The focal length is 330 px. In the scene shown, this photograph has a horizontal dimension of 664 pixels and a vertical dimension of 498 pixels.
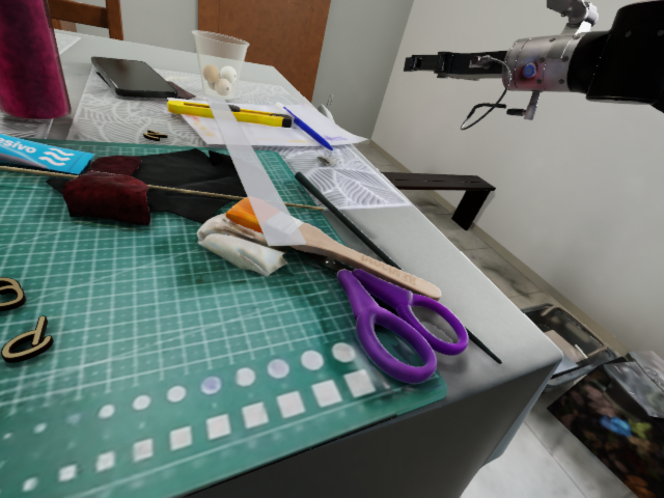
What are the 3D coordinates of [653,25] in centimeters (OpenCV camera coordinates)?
(27.9, -19.5, 30.0)

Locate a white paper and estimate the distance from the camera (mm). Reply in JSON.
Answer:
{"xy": [276, 135], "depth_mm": 410}

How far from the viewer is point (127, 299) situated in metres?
0.17

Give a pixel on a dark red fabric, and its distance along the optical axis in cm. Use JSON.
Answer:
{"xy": [128, 204], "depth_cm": 21.0}

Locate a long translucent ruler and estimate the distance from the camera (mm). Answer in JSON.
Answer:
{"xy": [248, 172], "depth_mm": 273}

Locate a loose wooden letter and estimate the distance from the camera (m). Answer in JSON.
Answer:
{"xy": [36, 335], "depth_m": 0.139}

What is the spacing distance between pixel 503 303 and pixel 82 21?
111.7cm

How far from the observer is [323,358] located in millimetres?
171

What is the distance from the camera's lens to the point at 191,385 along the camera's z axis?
0.470 feet

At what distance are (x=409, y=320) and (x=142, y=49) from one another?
755mm

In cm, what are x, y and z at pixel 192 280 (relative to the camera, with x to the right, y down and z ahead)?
(-8.2, 1.9, 19.1)

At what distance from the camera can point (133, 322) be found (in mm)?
160

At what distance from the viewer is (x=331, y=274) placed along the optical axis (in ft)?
0.74

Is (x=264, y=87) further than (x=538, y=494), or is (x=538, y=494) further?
(x=538, y=494)

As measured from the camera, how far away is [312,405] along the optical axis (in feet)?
0.49

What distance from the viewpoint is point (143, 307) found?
0.553ft

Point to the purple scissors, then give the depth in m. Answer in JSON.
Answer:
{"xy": [424, 342], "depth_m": 0.182}

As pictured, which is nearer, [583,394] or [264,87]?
[264,87]

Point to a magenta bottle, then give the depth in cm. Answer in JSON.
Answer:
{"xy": [3, 26], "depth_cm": 25.5}

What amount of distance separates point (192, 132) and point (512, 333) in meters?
0.36

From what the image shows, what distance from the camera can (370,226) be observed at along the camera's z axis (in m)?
0.30

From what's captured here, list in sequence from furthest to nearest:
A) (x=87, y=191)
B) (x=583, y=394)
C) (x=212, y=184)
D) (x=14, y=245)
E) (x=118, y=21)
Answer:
(x=583, y=394)
(x=118, y=21)
(x=212, y=184)
(x=87, y=191)
(x=14, y=245)

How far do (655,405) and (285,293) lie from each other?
4.201 feet
